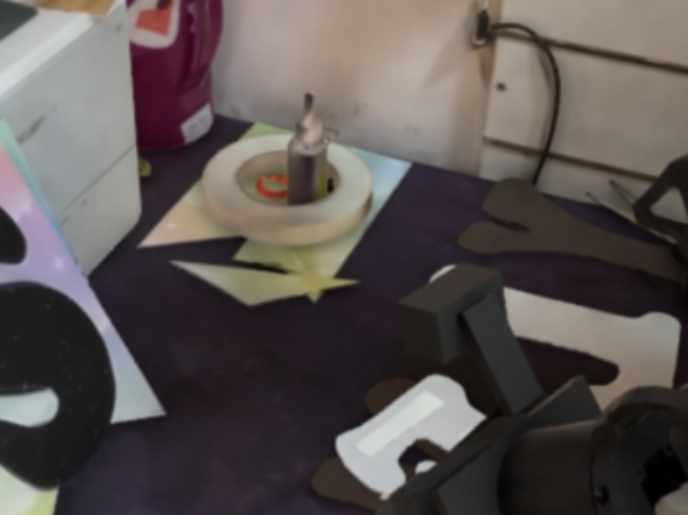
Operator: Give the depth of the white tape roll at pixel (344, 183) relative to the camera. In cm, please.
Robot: around 98.7 centimeters
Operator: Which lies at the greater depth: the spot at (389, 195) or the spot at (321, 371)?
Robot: the spot at (389, 195)
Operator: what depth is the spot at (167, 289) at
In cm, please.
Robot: around 90.0 centimeters
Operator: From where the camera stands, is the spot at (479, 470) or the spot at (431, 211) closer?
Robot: the spot at (479, 470)
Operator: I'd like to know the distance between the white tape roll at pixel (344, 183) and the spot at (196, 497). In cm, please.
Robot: around 33.6 centimeters
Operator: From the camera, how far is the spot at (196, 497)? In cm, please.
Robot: around 74.0 centimeters
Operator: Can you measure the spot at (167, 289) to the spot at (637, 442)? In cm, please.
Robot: around 50.5 centimeters
